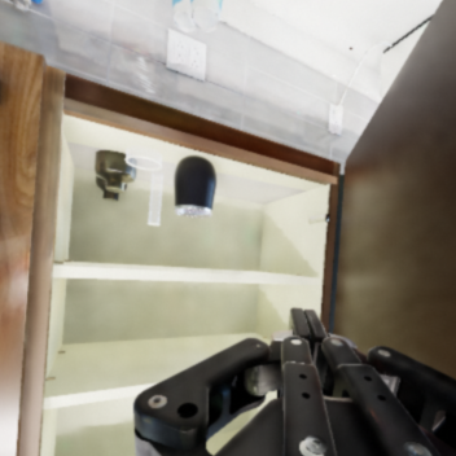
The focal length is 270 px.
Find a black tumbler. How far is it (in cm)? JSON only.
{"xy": [187, 183], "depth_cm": 52.8}
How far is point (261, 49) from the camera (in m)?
0.916
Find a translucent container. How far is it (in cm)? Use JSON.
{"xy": [136, 159], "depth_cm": 57.3}
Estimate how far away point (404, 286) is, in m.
0.299
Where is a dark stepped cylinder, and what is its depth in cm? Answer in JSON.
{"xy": [109, 166], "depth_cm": 54.9}
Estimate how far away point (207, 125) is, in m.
0.511
